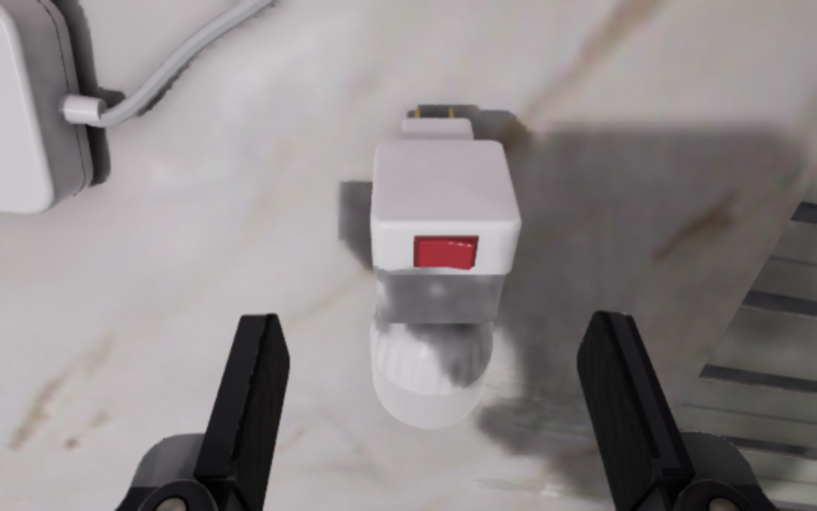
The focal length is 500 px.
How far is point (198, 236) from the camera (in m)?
0.218
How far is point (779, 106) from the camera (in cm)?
19.5
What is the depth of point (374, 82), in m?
0.189
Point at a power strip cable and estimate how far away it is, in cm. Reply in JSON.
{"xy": [243, 13], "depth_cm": 17.3}
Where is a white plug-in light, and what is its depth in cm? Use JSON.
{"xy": [423, 226], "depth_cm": 13.4}
